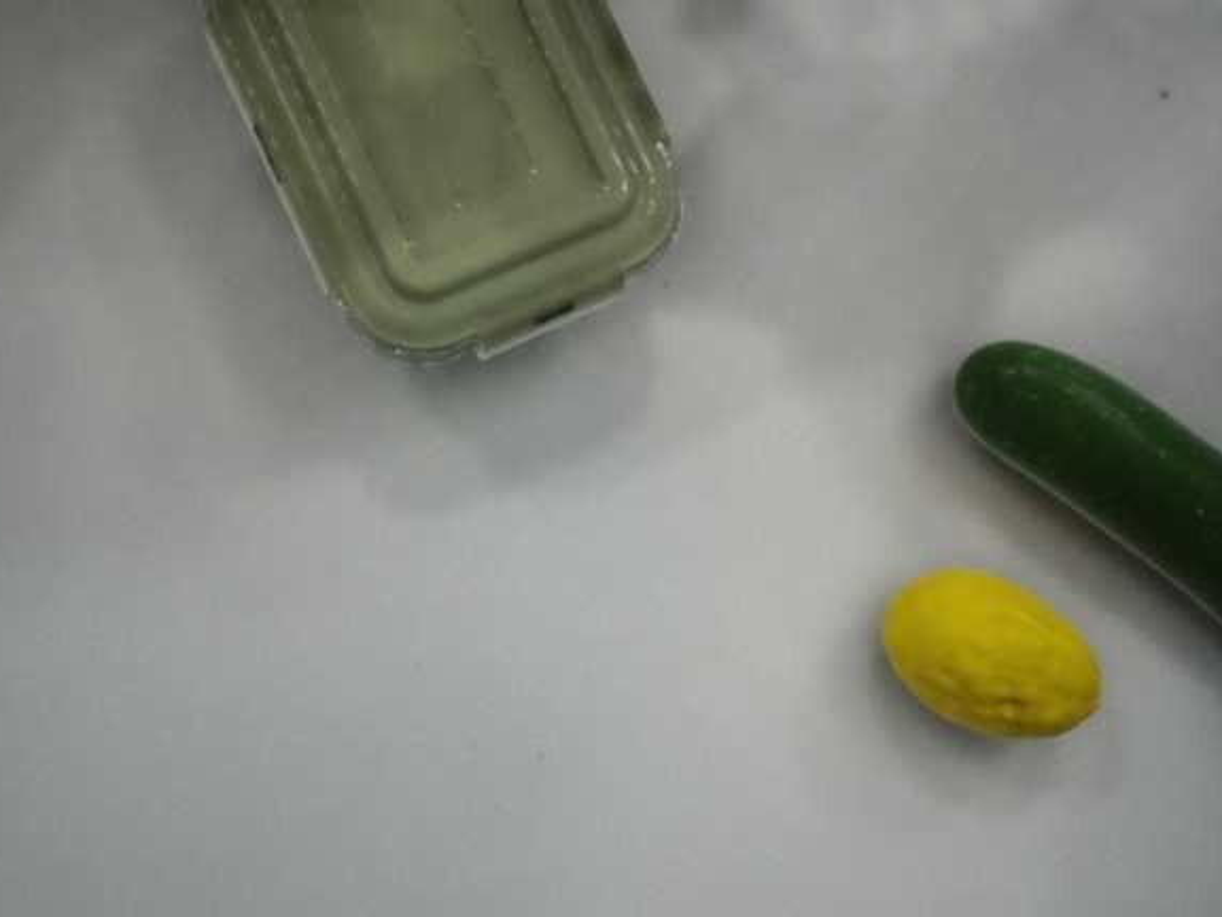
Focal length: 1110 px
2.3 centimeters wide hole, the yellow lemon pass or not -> no
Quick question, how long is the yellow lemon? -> roughly 6.7 centimeters
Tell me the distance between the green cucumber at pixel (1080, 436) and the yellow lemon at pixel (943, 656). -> roughly 8.0 centimeters
